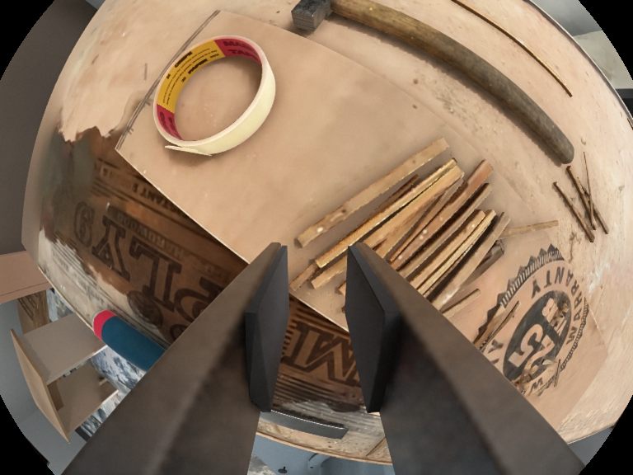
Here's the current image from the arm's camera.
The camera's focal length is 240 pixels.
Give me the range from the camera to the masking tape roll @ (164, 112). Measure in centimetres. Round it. Roughly 14 centimetres
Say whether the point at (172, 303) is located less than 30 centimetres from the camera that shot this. Yes
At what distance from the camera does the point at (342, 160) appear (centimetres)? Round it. Roughly 15 centimetres
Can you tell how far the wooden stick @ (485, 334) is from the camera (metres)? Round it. Roughly 0.15 metres
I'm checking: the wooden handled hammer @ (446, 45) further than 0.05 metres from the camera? Yes
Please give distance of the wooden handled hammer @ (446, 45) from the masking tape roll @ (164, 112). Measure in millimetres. Roughly 221 millimetres
